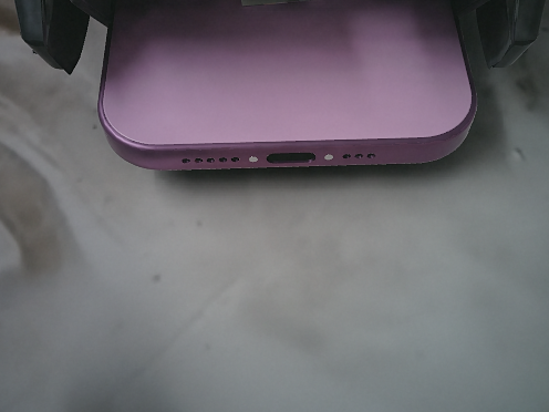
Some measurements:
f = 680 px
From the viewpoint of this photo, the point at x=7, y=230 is 0.134 metres away.
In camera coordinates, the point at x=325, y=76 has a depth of 0.129 metres.
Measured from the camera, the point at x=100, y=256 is 0.131 metres away.
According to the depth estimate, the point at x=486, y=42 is 0.128 metres from the camera.
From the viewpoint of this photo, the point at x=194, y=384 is 0.119 metres away.
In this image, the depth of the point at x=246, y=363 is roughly 0.120 metres.
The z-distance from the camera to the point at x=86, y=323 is 0.125 metres.
